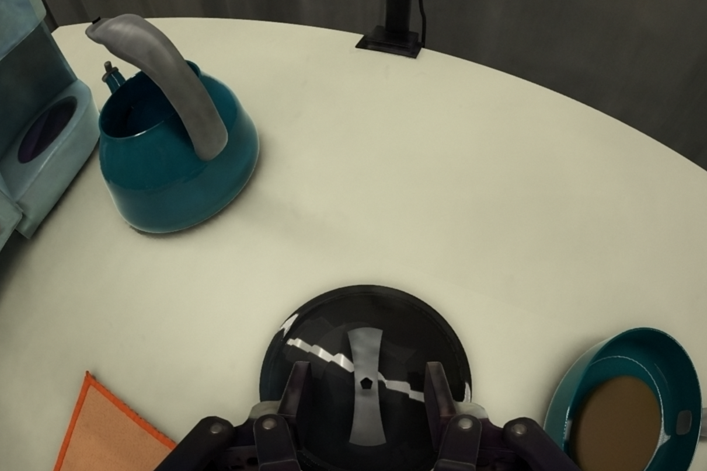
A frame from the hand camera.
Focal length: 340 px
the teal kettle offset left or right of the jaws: 10 centimeters to the left
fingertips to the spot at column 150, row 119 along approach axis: 12 centimeters
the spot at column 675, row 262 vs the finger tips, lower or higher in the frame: higher
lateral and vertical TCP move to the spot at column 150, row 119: 18 centimeters to the left, 14 centimeters up
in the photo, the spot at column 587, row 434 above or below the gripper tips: below
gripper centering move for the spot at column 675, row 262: 24 centimeters to the right, 3 centimeters up
